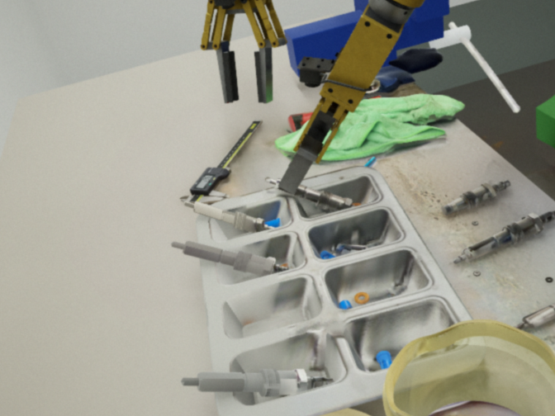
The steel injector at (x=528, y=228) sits 26.3 inches from the camera.
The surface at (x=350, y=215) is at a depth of 27.9 inches.
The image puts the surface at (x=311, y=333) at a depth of 22.6 inches.
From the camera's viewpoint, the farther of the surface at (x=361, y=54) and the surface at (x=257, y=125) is the surface at (x=257, y=125).
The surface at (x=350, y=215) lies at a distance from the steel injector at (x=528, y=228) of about 7.6 inches.
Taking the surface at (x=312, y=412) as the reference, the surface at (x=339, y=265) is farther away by 5.5 inches.
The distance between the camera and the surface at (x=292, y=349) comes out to 22.7 inches.
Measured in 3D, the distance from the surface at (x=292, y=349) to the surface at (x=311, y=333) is 0.9 inches.
